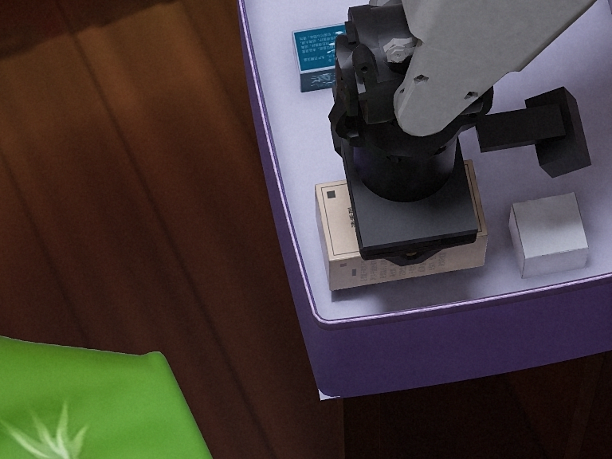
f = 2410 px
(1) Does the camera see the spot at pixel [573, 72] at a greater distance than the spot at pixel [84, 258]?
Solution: nope
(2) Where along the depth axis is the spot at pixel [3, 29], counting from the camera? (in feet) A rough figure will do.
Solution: About 7 ft.
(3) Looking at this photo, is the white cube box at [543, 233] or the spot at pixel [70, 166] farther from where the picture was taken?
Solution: The spot at pixel [70, 166] is deeper.
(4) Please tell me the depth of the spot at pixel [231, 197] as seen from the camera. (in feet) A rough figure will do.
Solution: Looks like 7 ft.
